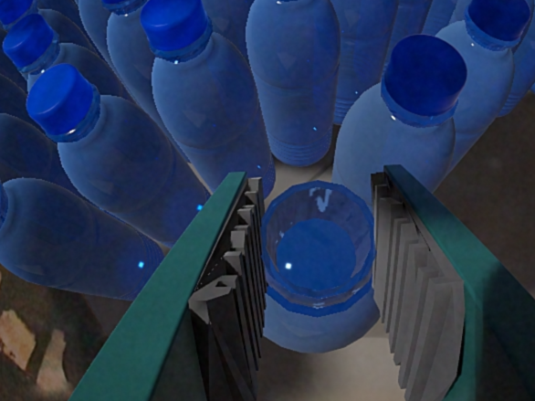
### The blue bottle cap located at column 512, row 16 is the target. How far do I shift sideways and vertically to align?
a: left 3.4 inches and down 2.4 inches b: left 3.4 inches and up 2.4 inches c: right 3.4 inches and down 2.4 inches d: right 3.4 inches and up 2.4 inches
d: right 3.4 inches and up 2.4 inches

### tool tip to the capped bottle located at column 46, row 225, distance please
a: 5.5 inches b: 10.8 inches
a: 5.5 inches

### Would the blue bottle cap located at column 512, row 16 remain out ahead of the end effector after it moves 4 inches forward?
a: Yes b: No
b: No

